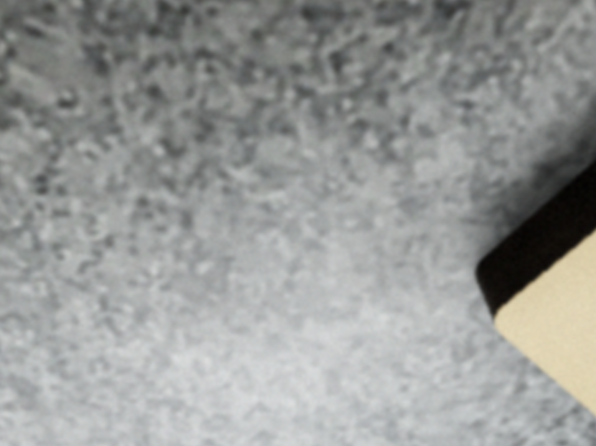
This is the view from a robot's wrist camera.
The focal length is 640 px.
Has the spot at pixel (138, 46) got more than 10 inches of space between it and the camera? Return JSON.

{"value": false}

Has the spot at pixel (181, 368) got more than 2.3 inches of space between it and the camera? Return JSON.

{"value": true}

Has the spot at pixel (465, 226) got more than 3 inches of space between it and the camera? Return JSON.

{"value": true}

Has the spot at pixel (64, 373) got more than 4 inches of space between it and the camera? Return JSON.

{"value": true}

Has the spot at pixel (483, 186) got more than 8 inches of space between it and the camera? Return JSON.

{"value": false}

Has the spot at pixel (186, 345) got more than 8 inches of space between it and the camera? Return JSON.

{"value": false}

